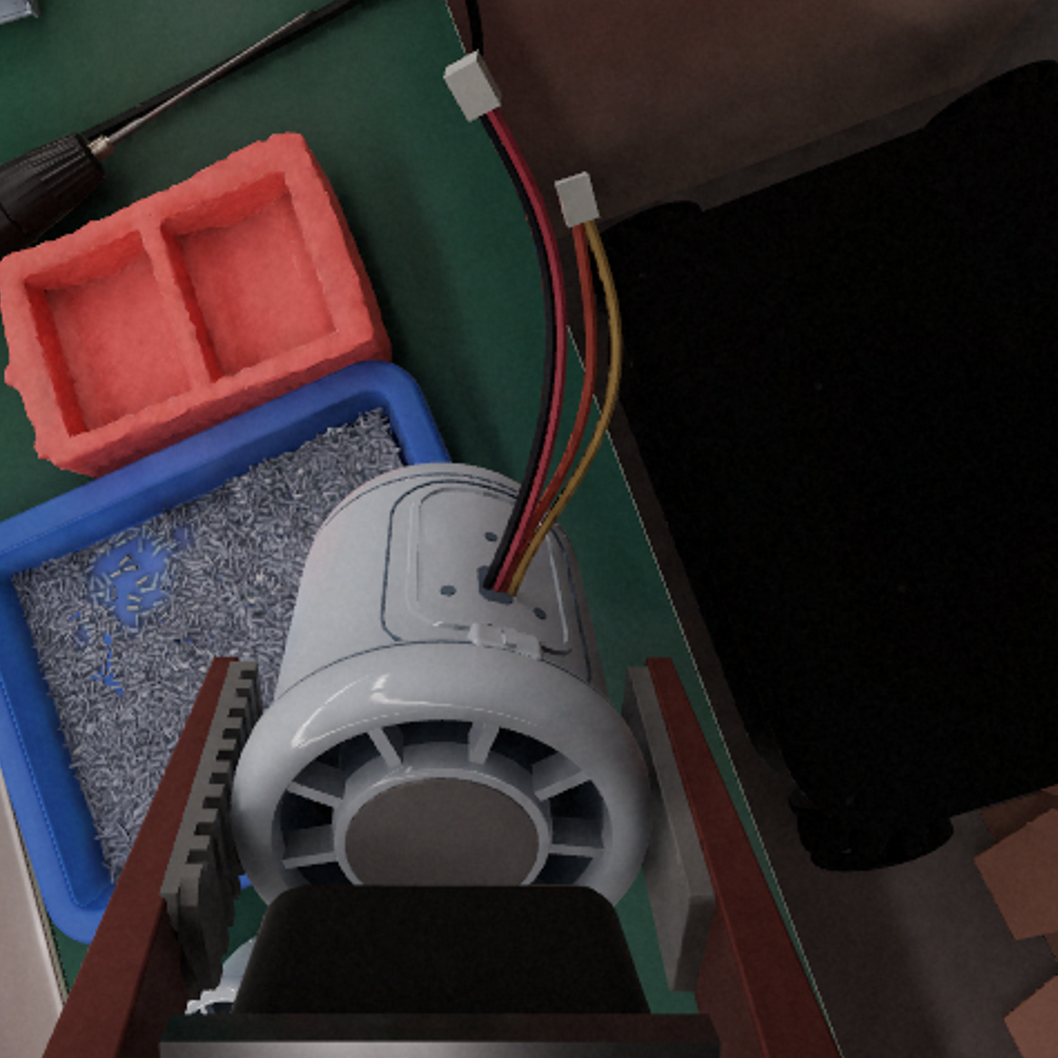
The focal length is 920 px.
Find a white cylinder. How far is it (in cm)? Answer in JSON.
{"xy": [500, 682], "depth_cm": 10.8}
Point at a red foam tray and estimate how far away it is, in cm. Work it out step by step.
Pixel: (152, 375)
Edges: (4, 378), (354, 239)
Span in the image = √((354 - 4)² + (378 - 239)²) = 377 px
Actual span ≈ 15.7 cm
Distance from the camera = focal length × actual span / span in the image = 920 × 15.7 / 377 = 38.3 cm
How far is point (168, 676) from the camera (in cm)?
39.6
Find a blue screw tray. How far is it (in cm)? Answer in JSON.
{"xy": [310, 410], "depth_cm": 37.8}
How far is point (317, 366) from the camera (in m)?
0.371
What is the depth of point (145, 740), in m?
0.397
